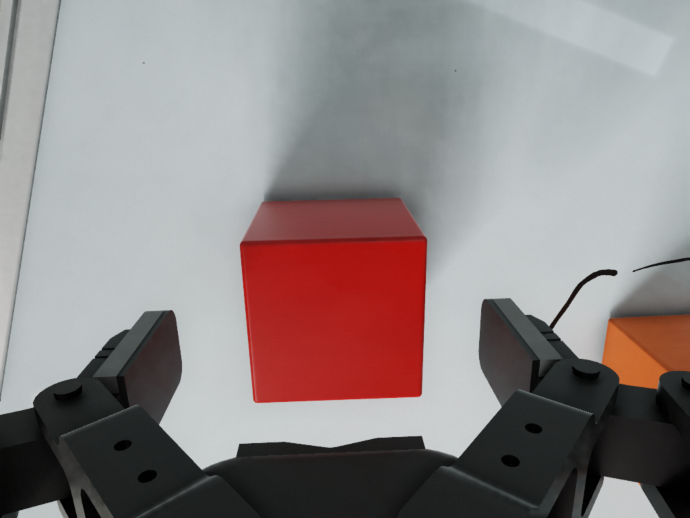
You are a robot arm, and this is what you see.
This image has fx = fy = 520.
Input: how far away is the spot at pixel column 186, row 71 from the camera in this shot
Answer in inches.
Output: Roughly 6.7 inches from the viewpoint.
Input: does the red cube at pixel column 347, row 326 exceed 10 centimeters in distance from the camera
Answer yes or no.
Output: Yes.
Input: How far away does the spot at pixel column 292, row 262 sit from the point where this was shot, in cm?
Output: 13.9 centimeters from the camera.
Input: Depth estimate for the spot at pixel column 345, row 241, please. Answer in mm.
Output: The depth is 138 millimeters.
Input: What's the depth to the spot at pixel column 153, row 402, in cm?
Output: That's 12.5 centimeters.
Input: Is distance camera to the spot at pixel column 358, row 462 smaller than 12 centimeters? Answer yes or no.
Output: Yes.
